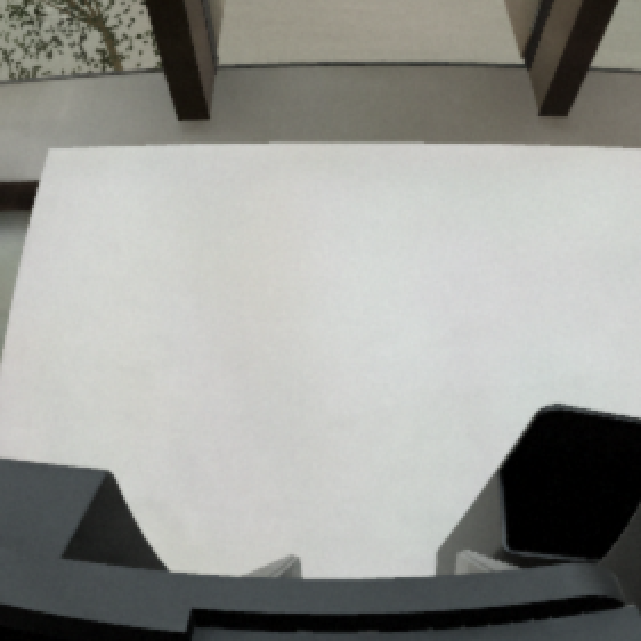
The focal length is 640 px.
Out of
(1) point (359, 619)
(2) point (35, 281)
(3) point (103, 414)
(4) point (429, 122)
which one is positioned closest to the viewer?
(1) point (359, 619)

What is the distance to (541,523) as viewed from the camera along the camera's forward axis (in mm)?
265

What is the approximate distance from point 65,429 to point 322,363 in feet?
0.550

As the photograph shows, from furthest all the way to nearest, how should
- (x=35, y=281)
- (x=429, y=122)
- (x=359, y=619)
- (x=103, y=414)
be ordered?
(x=429, y=122) > (x=35, y=281) > (x=103, y=414) > (x=359, y=619)

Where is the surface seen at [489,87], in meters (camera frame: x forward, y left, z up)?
(1.281, -0.362, 0.499)

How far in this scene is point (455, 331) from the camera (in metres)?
0.397

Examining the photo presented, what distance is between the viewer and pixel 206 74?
1.201m

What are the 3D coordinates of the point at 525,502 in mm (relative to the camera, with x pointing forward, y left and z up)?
(255, -84, -79)

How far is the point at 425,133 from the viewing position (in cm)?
123.7

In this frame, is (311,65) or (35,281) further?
(311,65)

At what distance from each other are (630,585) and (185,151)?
1.454 feet

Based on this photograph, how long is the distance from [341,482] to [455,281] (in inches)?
5.84

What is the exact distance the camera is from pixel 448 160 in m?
0.445

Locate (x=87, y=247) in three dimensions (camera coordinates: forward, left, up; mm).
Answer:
(424, 162, 47)

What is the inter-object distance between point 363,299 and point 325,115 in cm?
94.2

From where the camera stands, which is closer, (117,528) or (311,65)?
(117,528)

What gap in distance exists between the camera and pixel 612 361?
1.265 ft

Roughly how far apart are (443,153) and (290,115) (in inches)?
34.57

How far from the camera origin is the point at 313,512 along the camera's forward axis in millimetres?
359

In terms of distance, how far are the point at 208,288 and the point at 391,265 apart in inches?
4.71

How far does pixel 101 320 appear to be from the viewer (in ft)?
1.327

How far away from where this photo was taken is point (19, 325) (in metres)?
0.404

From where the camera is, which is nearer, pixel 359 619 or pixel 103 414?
pixel 359 619
